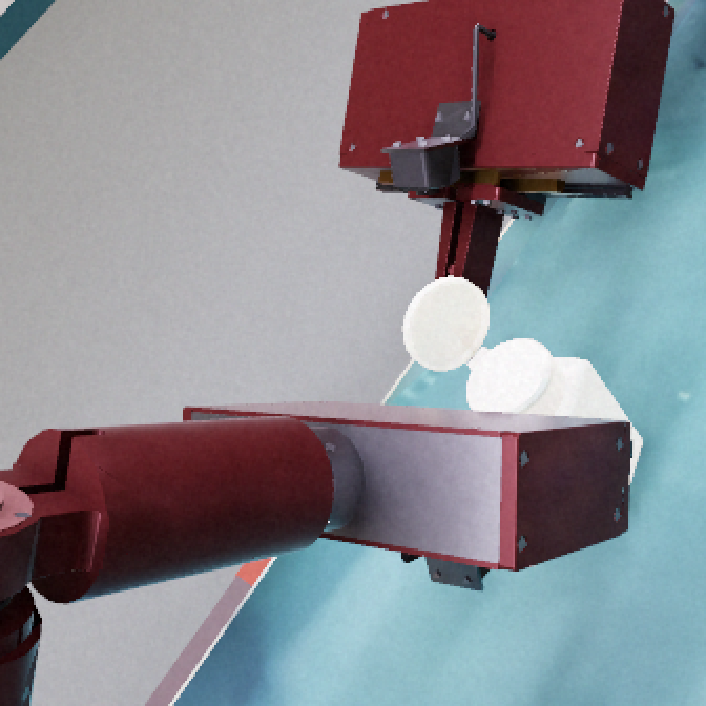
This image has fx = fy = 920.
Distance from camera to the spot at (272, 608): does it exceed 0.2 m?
yep
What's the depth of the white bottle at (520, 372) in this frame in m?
around 0.43 m
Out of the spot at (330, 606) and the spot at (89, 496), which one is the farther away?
the spot at (330, 606)
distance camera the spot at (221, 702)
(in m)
around 0.54 m
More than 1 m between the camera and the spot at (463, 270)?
nope
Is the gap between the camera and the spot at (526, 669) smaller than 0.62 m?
yep
